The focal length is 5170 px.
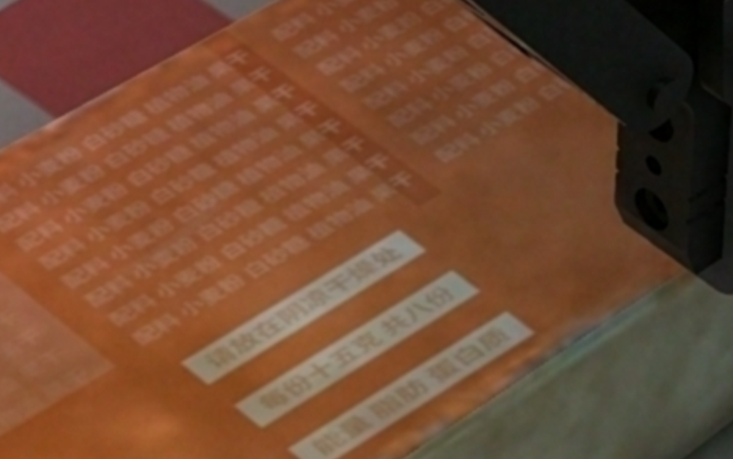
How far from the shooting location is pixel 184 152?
2.625 ft

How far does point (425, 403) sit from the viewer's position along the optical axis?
76.0cm

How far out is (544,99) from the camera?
0.811 meters

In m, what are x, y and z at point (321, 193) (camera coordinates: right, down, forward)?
(-0.007, -0.006, 0.794)

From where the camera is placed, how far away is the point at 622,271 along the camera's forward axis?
782 mm

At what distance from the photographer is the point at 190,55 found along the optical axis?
81.7 centimetres

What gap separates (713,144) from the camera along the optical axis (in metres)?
0.684

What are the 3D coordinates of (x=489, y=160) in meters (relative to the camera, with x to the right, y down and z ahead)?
(0.019, -0.011, 0.800)

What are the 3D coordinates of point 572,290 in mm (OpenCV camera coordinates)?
(31, 9, 778)

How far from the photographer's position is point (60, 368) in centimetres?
76.3

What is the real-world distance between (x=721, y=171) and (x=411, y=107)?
0.127 m

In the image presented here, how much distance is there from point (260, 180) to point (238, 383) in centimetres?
4.5

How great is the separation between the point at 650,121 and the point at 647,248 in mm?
126

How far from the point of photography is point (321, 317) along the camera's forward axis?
0.773m

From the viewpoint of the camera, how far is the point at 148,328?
2.527 feet
